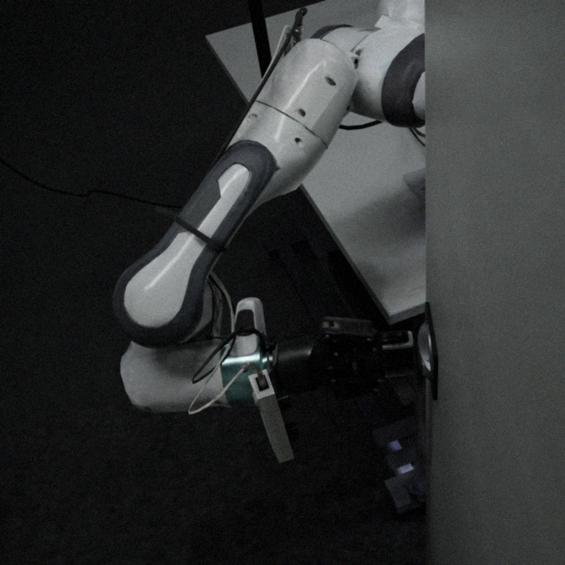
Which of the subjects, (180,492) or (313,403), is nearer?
(180,492)

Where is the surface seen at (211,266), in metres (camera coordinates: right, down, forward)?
(-0.079, -0.017, 0.809)

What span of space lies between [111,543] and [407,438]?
0.793 m

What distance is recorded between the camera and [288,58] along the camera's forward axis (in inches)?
34.37

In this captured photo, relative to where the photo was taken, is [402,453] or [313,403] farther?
[313,403]

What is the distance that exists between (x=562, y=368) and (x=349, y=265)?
1.565 m

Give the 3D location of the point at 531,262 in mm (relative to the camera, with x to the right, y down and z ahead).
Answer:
(108, -8, 316)

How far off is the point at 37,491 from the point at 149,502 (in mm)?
323

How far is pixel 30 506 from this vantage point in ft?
6.367

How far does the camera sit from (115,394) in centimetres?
217.3

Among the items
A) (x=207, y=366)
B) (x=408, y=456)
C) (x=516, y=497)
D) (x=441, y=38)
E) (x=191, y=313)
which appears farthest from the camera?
(x=408, y=456)

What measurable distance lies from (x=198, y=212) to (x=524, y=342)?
517 mm

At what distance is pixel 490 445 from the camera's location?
1.567ft

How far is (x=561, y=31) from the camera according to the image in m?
0.243

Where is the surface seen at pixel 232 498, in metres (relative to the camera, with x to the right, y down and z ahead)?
(-0.128, 0.555, 1.876)

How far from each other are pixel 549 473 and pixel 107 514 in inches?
69.10

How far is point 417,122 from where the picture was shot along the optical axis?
2.991ft

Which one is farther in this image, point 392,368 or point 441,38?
point 392,368

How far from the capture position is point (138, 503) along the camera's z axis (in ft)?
6.244

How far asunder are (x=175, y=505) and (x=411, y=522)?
1.976 ft

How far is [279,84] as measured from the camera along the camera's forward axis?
86.0cm

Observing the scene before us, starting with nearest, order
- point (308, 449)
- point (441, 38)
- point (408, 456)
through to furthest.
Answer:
point (441, 38) → point (408, 456) → point (308, 449)

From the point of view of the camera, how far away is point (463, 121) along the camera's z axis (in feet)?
1.566
